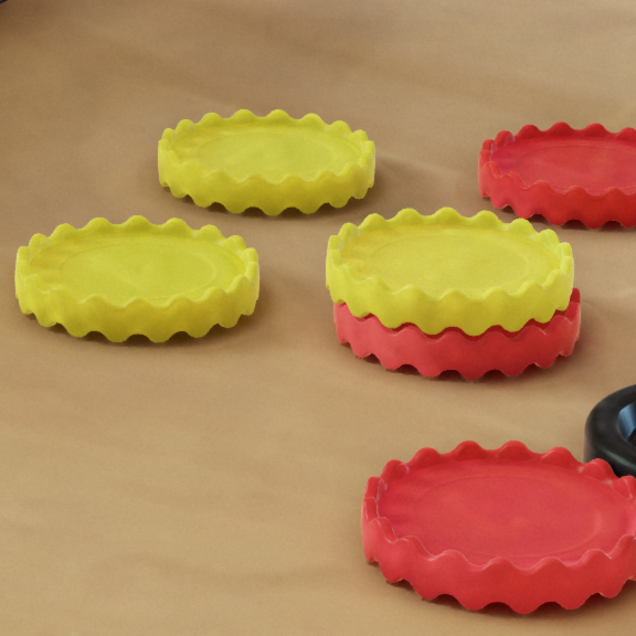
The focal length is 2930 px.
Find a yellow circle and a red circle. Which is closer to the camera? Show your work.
Yellow circle: pixel (435, 260), depth ≈ 37.5 cm
Red circle: pixel (529, 506), depth ≈ 32.0 cm
Comparison: 32.0 < 37.5
Closer: red circle
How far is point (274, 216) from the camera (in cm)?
41.5
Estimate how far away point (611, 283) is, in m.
0.397
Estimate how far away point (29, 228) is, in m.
0.406
